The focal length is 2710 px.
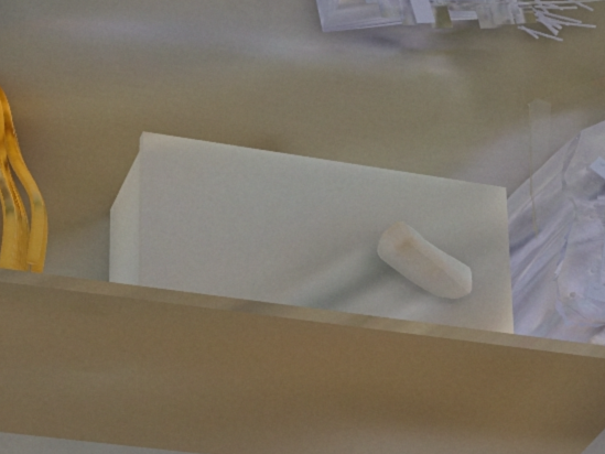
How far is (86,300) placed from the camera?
2.18 meters

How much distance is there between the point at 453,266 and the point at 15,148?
41.9cm

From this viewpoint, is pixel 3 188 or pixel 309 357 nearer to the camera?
pixel 309 357

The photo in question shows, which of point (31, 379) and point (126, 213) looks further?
point (126, 213)

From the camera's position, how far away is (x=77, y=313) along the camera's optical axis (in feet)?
7.21

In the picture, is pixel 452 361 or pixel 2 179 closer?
pixel 452 361

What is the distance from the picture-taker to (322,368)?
7.522 feet

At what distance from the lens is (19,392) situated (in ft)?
7.64

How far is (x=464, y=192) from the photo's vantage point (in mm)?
2481

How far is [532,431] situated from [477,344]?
0.19 m

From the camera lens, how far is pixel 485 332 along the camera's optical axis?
88.91 inches

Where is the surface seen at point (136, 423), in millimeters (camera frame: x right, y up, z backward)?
(-146, -173, -2386)

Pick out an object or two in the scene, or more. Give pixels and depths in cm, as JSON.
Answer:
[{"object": "wooden board", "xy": [281, 361], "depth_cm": 228.0}]

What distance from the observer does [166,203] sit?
93.88 inches

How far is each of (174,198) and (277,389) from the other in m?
0.20

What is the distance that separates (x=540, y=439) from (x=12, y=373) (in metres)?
0.48

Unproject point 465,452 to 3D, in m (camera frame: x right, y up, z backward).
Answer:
(0.148, -0.204, -2.450)

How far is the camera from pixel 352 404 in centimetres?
235.7
